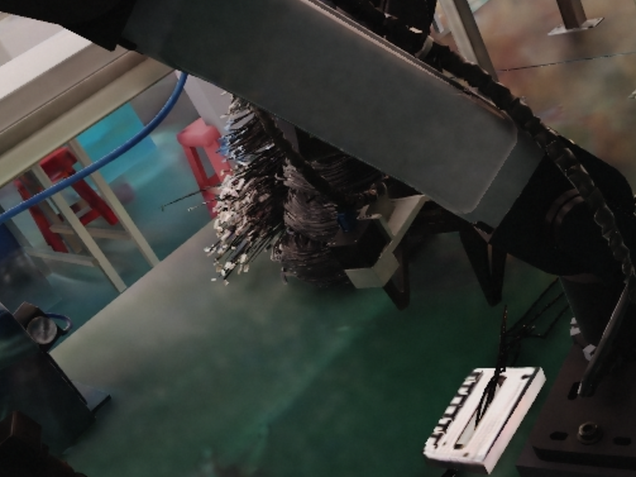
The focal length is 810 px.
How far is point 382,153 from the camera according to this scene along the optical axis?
38.4cm

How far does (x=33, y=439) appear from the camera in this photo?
43.4cm

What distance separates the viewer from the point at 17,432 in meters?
0.427

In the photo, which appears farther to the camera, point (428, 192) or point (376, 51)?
point (428, 192)

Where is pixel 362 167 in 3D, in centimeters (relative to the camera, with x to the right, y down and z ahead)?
(5.5, -8.7, 101.3)

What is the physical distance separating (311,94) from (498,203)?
10.5cm

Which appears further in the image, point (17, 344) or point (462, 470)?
point (17, 344)

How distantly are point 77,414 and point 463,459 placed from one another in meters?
0.585

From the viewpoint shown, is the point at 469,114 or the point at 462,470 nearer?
the point at 469,114

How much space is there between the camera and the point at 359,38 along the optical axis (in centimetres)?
36.6

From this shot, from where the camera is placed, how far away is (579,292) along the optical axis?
1.447ft

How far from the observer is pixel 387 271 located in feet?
2.028

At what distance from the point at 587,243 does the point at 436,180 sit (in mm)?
81

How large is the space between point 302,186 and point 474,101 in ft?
2.362

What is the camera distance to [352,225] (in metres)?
0.610

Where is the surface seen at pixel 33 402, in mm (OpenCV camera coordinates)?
(-353, 205, 1024)

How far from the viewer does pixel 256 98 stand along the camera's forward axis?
36.8cm
